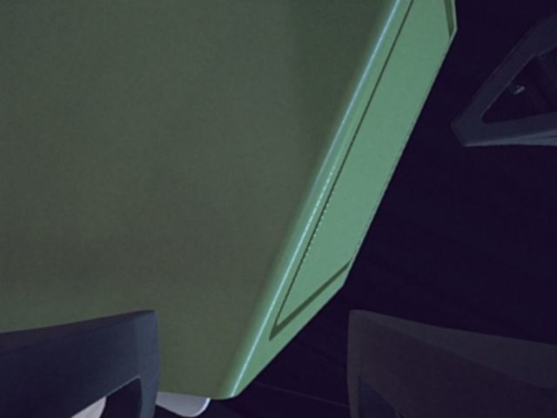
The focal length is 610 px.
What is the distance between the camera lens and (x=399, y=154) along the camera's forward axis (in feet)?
0.857

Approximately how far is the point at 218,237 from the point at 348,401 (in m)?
1.711

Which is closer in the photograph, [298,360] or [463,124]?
[463,124]

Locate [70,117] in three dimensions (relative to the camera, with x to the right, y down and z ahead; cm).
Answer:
(-5.3, -2.3, 15.7)

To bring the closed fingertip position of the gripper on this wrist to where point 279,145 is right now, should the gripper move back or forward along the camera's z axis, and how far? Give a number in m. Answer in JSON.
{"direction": "forward", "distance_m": 0.026}

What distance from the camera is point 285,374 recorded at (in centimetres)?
178.8

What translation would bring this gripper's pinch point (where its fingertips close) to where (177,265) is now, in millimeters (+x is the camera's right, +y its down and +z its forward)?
(-20, -12, 36)

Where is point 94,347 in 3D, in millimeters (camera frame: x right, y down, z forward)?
(-23, 18, 78)

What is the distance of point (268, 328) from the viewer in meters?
0.152

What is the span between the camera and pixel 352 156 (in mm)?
156

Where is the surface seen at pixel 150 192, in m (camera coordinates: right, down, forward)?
(-0.032, -0.004, 0.152)

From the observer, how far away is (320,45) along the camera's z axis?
137 millimetres

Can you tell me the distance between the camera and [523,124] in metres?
0.343

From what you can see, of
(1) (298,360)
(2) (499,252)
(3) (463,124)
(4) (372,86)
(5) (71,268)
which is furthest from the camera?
(1) (298,360)

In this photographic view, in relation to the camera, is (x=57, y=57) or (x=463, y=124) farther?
(x=463, y=124)

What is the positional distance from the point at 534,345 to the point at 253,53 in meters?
0.100

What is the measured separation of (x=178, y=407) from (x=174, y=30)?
95mm

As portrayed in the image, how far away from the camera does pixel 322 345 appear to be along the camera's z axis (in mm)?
1574

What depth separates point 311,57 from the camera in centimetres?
13.8

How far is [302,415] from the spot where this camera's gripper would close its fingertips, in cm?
166.3

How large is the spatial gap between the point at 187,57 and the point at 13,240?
0.227 feet

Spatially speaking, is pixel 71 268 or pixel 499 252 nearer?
pixel 71 268

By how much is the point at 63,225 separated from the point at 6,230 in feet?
0.058

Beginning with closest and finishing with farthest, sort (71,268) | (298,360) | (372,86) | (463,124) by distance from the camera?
(372,86) < (71,268) < (463,124) < (298,360)

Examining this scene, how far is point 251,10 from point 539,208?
4.849 feet

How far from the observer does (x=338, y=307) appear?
1835 millimetres

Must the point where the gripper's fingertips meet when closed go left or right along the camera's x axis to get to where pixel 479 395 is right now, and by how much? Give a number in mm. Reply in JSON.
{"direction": "right", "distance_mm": 20}
